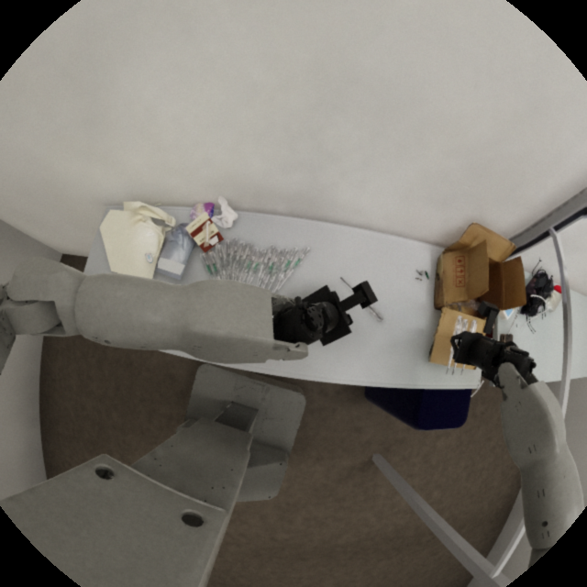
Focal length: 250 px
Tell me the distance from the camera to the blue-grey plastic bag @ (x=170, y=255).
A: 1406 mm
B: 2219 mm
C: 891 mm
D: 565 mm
D: 565 mm
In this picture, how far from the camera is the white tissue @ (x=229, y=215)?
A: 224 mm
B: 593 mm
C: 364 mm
B: 593 mm
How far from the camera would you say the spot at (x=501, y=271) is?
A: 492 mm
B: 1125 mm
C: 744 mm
A: 492 mm
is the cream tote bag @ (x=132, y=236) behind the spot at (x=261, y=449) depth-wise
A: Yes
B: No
B: No
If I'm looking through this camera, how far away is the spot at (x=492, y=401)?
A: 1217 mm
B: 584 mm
A: 1217 mm
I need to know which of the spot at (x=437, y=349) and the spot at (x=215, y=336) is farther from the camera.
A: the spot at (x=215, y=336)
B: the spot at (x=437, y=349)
B: the spot at (x=437, y=349)
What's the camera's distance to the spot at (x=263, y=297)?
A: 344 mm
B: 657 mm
A: 344 mm
